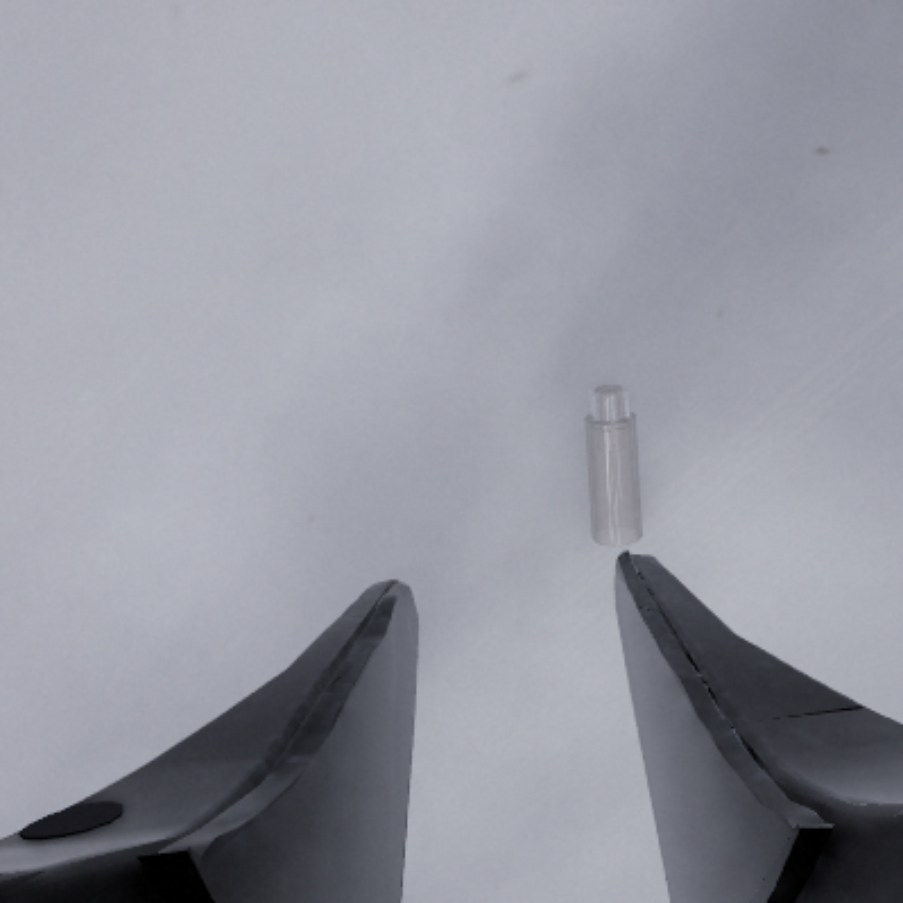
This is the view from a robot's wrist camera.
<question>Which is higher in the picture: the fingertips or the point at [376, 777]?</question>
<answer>the fingertips</answer>
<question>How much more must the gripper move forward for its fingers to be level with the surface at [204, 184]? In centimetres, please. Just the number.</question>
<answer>8.1</answer>
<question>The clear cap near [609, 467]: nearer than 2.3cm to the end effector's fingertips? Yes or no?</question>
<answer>no</answer>
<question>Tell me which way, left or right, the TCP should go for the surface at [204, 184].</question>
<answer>left</answer>
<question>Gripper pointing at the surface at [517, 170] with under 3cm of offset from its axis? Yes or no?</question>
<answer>yes</answer>
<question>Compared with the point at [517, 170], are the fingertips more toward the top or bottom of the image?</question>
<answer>bottom</answer>
